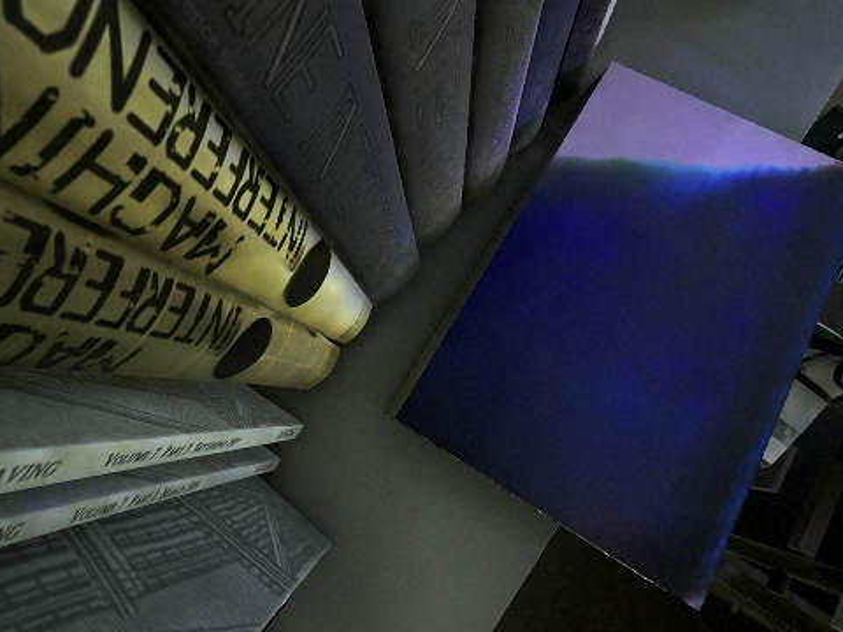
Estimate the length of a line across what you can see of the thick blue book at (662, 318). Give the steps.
Actual size ~ 14.9 cm
Opposite edges: (501, 223), (788, 394)
Size in pixels = sqrt((788 - 501)**2 + (394 - 223)**2) = 334 px
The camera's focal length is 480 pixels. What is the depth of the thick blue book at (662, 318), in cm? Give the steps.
Depth = focal length * actual size / size in pixels = 480 * 14.9 / 334 = 21.4 cm
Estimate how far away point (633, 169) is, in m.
0.244
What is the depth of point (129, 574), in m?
0.110
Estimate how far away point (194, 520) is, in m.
0.153
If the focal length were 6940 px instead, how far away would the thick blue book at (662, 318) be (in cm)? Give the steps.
Depth = focal length * actual size / size in pixels = 6940 * 14.9 / 334 = 309.6 cm
